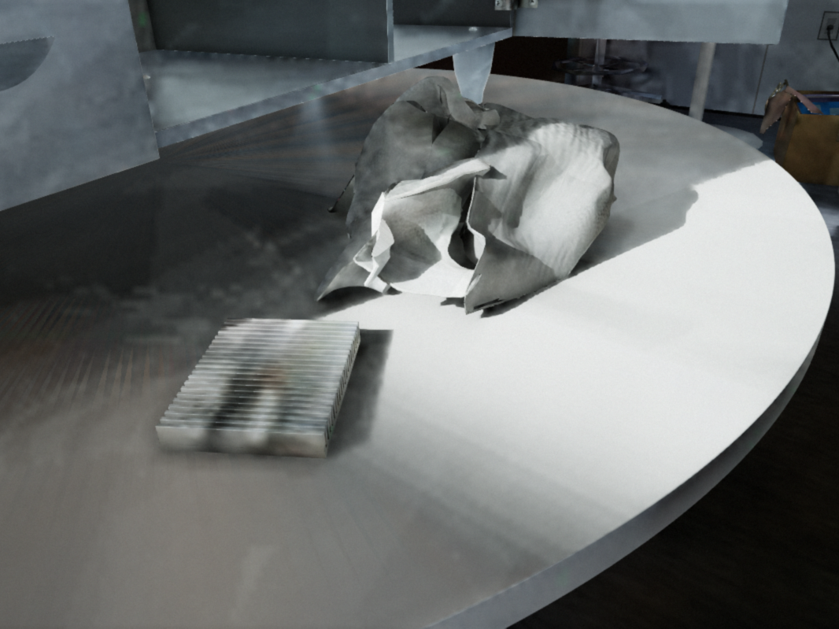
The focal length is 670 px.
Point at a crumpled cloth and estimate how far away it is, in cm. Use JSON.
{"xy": [489, 175], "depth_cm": 33.9}
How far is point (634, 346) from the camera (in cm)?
29.2
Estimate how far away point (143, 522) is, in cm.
21.3
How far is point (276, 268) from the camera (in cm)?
37.8
